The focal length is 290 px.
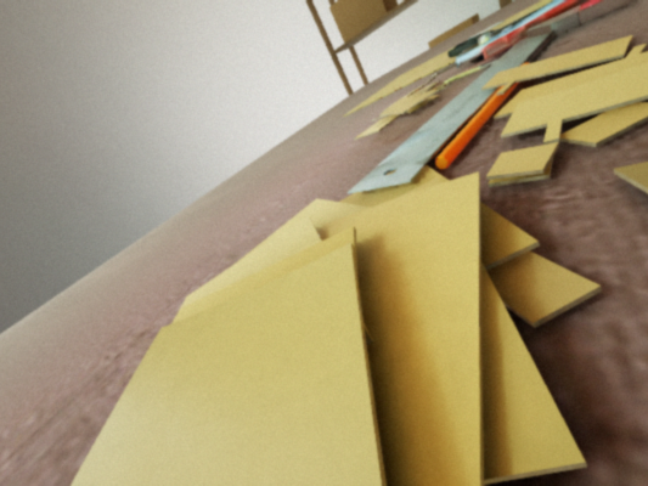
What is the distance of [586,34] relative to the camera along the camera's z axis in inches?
7.94

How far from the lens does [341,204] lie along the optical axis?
146 millimetres

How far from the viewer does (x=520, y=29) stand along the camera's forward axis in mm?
288

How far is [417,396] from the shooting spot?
0.044m

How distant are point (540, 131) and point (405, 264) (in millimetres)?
100

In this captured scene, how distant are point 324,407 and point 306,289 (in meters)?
0.030

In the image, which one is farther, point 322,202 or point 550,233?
point 322,202

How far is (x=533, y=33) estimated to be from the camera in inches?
10.64

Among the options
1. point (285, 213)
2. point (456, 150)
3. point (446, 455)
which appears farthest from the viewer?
point (285, 213)

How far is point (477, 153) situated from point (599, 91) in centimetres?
4.8

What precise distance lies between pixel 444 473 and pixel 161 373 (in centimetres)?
7.0

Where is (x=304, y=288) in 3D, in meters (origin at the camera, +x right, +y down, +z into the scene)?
(-0.004, 0.011, 0.071)

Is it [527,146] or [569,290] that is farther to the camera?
[527,146]

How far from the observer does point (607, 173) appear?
77 millimetres

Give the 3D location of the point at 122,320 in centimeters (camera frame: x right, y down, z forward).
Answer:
(-13.4, 5.1, 20.2)

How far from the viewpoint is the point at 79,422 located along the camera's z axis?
11.7 centimetres

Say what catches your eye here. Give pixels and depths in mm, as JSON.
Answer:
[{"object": "steel ruler", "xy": [420, 147], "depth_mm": 156}, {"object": "yellow-tan card scrap", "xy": [533, 294], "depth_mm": 56}]

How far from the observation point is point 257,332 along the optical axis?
0.224 feet
